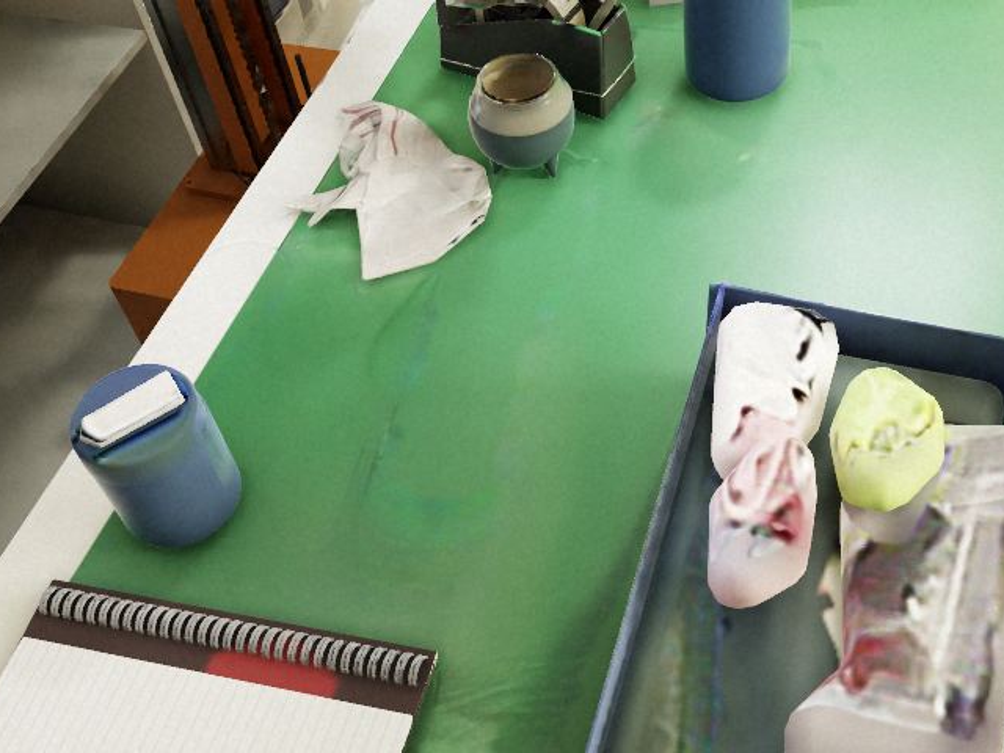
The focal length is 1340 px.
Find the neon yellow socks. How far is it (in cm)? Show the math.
Pixel: (876, 418)
Endpoints: (829, 439), (944, 439)
Size in the image = 944 - 829 = 115 px
Physical size ≈ 6.1 cm
Distance = focal length * physical size / size in the image = 1340 * 6.1 / 115 = 71.1 cm
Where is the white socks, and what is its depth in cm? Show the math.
Pixel: (752, 341)
Endpoints: (714, 389), (826, 397)
Size in the image = sqrt((826 - 714)^2 + (397 - 389)^2) = 112 px
Physical size ≈ 6.5 cm
Distance = focal length * physical size / size in the image = 1340 * 6.5 / 112 = 77.8 cm
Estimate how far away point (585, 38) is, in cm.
103.5
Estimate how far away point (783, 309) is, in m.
0.798
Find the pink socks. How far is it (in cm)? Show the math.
Pixel: (755, 549)
Endpoints: (709, 520), (814, 523)
Size in the image = sqrt((814 - 709)^2 + (523 - 520)^2) = 105 px
Physical size ≈ 5.4 cm
Distance = focal length * physical size / size in the image = 1340 * 5.4 / 105 = 68.9 cm
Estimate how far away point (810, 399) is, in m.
0.758
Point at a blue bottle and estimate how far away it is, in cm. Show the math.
Pixel: (207, 505)
Endpoints: (127, 527), (227, 448)
Size in the image = sqrt((227 - 127)^2 + (527 - 448)^2) = 127 px
Physical size ≈ 8.1 cm
Distance = focal length * physical size / size in the image = 1340 * 8.1 / 127 = 85.5 cm
